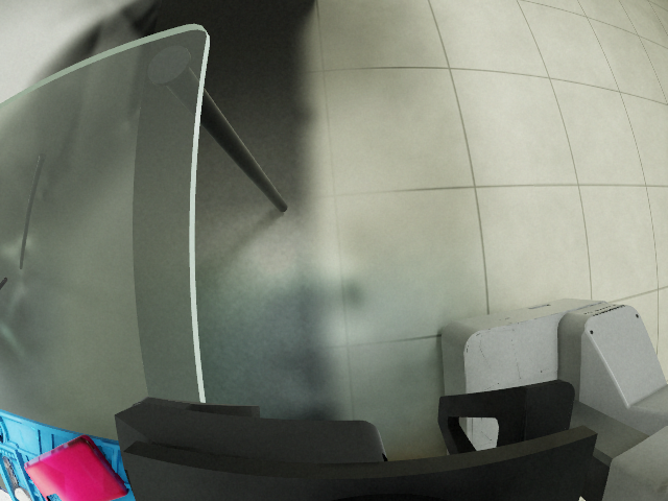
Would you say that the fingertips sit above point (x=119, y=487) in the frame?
Yes.
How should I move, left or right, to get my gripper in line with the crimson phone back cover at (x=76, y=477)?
Confirmed: left.
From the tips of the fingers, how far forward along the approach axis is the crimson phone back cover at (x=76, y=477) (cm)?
About 8.1 cm along the axis.
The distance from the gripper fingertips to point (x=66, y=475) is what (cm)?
That's about 33.8 cm.
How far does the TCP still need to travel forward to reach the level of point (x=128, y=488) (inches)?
About 3.5 in.
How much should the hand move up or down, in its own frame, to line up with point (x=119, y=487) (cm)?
It's 14.1 cm down in the gripper's frame.
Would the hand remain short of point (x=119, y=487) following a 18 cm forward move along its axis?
no
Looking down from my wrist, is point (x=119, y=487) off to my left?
yes
